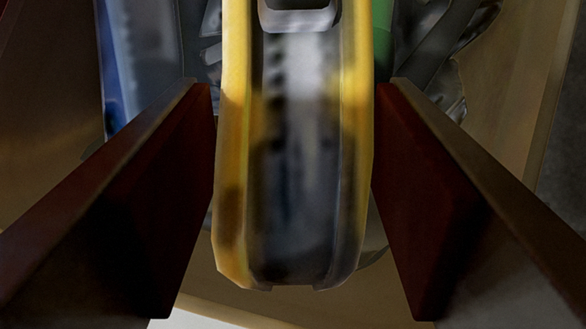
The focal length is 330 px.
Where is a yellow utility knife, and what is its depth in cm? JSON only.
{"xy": [262, 200], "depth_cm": 7.3}
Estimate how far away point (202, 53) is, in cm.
13.1
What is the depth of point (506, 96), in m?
0.106
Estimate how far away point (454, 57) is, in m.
0.151
